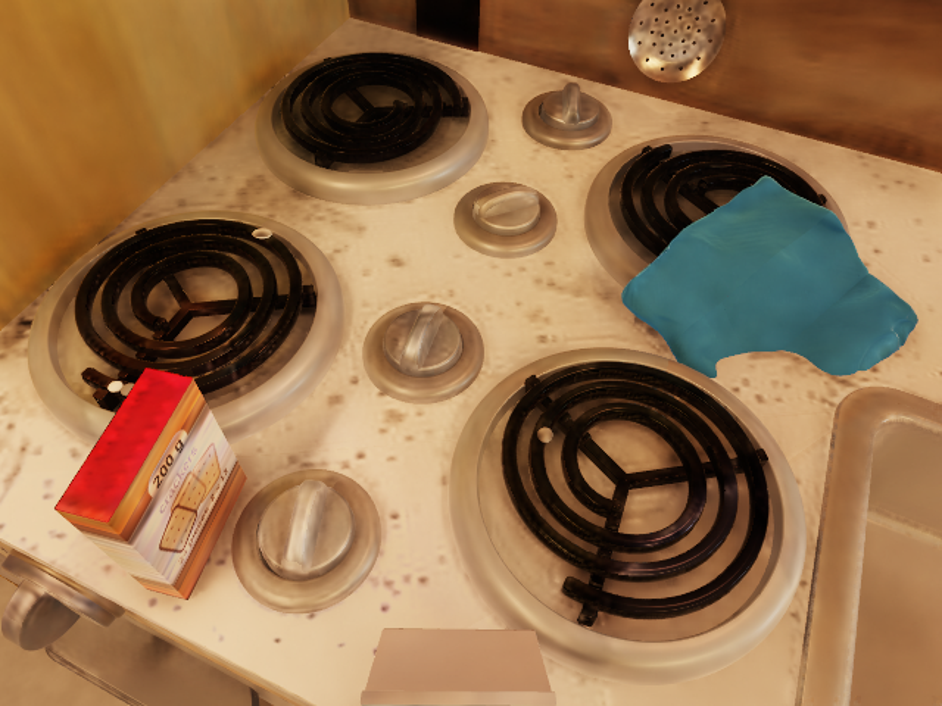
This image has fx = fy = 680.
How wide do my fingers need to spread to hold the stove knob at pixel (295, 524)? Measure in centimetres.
3.4 cm.

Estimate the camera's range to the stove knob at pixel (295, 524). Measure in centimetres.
23.5 cm.

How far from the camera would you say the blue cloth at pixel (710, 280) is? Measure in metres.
0.305 m.

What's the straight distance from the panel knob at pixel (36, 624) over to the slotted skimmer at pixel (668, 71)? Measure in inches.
16.4 in.

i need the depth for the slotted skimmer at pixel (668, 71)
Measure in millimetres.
391 mm.

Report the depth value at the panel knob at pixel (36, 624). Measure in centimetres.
28.1 cm.

